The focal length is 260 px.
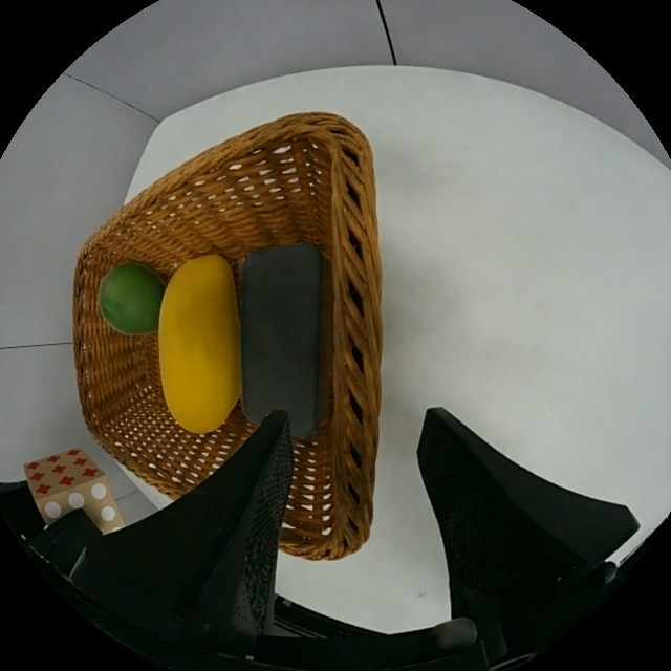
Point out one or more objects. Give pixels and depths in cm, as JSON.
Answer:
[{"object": "green lime", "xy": [130, 303], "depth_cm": 15.5}, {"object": "yellow mango", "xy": [198, 310], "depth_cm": 13.4}, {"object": "dark grey blackboard eraser", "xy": [280, 336], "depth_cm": 13.8}]

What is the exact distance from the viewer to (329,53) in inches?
5.76

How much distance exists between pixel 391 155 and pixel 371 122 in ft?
0.134

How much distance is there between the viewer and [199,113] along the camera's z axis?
222 millimetres

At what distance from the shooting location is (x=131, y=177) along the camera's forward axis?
0.284m

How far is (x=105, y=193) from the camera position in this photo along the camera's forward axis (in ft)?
0.831

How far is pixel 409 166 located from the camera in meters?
0.151

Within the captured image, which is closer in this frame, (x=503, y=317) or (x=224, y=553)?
(x=224, y=553)

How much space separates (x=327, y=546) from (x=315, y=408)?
7.2cm

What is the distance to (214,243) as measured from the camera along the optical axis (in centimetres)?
15.9

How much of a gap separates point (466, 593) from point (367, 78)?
12.61 inches

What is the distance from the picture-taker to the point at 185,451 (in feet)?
0.488

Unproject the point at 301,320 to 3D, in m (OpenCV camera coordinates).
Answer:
(-0.017, -0.008, 0.131)

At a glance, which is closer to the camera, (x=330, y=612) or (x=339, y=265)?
(x=339, y=265)

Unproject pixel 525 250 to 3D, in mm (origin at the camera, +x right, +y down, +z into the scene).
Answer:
(122, -55, 130)

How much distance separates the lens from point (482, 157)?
13.3 cm

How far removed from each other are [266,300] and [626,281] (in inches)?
9.98

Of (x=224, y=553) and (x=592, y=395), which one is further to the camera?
(x=592, y=395)
